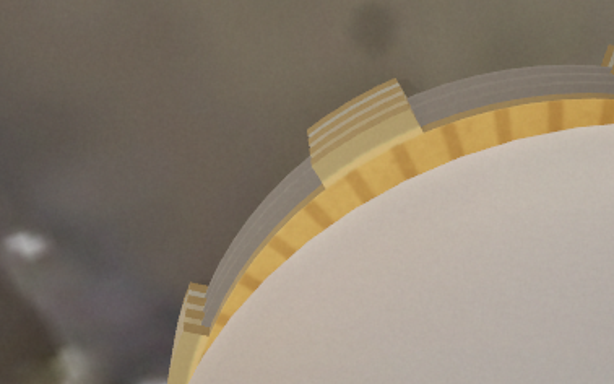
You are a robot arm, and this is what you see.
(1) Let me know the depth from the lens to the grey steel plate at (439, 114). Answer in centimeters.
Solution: 14.6 cm, roughly.
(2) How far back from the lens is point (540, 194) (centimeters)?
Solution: 11.8 cm, roughly.
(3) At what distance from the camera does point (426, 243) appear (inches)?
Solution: About 4.7 in.
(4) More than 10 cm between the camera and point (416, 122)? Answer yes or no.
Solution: yes
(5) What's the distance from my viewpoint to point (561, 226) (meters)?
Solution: 0.120 m.
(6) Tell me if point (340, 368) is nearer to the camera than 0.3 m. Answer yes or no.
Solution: yes
